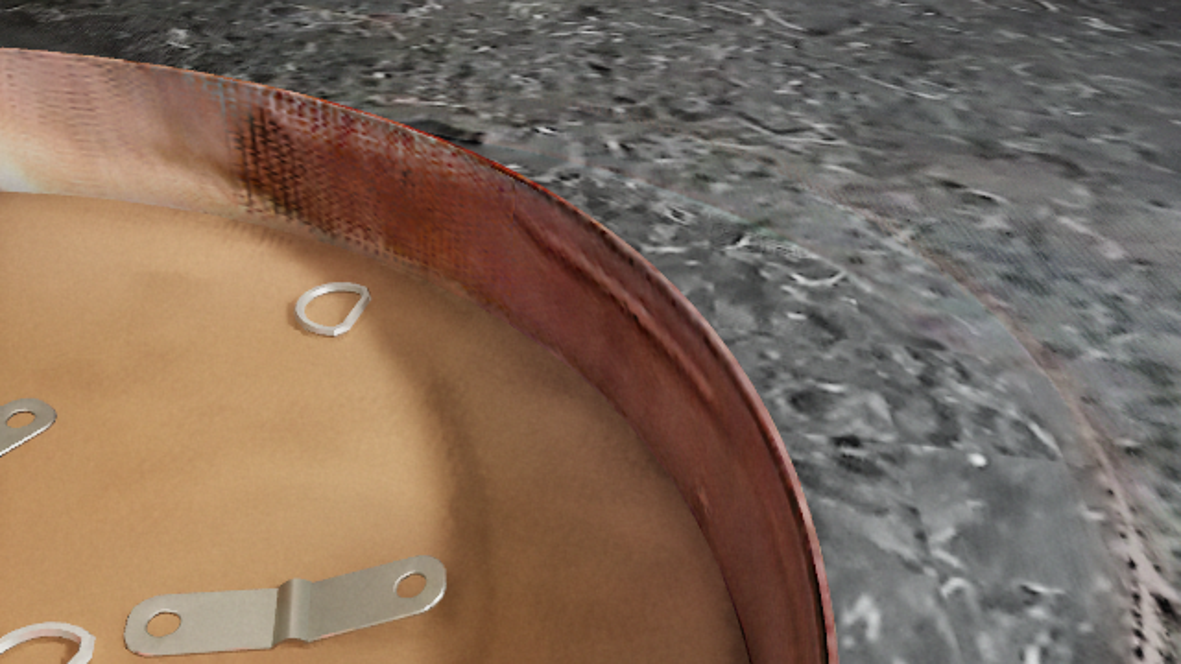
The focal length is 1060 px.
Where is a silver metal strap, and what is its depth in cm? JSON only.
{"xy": [303, 611], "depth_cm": 12.2}
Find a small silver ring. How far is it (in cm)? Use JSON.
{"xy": [320, 290], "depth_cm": 17.4}
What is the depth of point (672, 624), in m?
0.127
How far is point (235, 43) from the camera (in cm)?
26.8
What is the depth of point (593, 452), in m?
0.150
